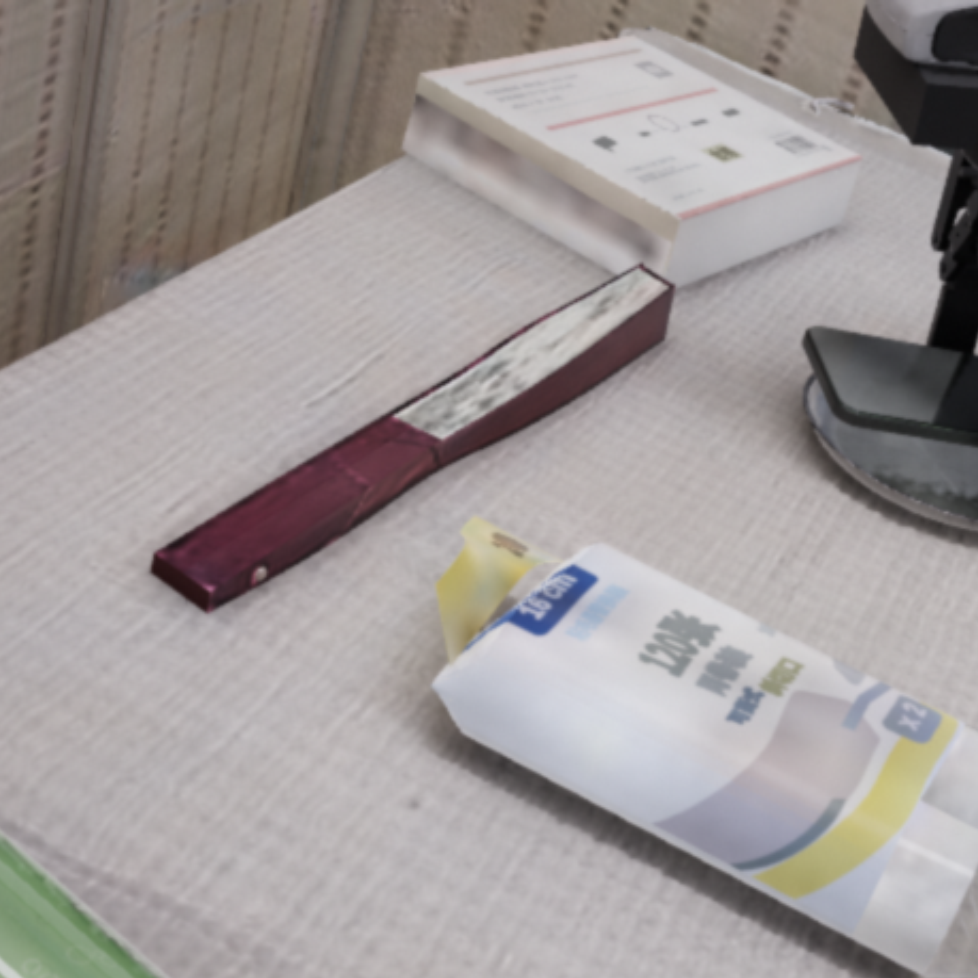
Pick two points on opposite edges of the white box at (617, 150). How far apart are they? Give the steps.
Actual size ≈ 20.4 cm
Endpoints: (457, 66), (791, 242)
Size in the image = sqrt((791 - 457)^2 + (242 - 66)^2) = 378 px
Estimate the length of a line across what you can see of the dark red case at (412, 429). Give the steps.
Actual size ≈ 3.1 cm
Endpoints: (398, 405), (437, 470)
Size in the image = sqrt((437 - 398)^2 + (470 - 405)^2) = 76 px
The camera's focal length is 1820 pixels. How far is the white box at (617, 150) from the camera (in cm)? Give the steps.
Depth = focal length * actual size / size in the image = 1820 * 20.4 / 378 = 98.2 cm
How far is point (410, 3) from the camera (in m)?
1.451
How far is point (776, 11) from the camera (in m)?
1.340
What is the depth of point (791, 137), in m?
1.035
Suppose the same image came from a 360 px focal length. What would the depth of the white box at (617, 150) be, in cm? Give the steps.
Depth = focal length * actual size / size in the image = 360 * 20.4 / 378 = 19.4 cm
